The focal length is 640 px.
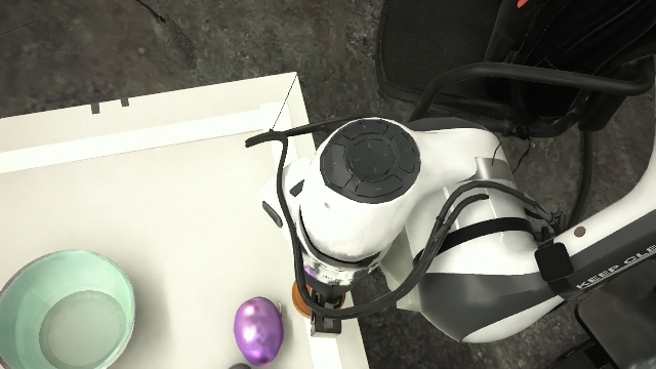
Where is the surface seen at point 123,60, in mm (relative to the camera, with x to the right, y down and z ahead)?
(-621, -375, 1952)

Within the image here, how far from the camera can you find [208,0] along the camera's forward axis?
2063mm

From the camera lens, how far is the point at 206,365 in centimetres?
80.2

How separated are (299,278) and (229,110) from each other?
18.25 inches

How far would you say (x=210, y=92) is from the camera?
97.7 centimetres

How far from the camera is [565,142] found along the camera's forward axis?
187.1 cm

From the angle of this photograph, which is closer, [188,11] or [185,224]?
[185,224]

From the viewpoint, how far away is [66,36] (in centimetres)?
198.6

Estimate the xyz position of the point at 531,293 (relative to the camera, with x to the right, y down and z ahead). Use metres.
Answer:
(0.144, 0.077, 0.454)

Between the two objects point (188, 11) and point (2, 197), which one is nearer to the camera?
point (2, 197)

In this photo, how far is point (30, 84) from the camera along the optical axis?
190.6cm

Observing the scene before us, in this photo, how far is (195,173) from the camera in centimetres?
91.7

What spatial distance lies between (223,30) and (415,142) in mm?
1656

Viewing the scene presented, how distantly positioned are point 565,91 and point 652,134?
79.6 cm

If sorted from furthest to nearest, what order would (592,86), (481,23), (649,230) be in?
(481,23) > (592,86) > (649,230)

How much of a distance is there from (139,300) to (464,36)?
97.1cm

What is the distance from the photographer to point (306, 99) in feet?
6.267

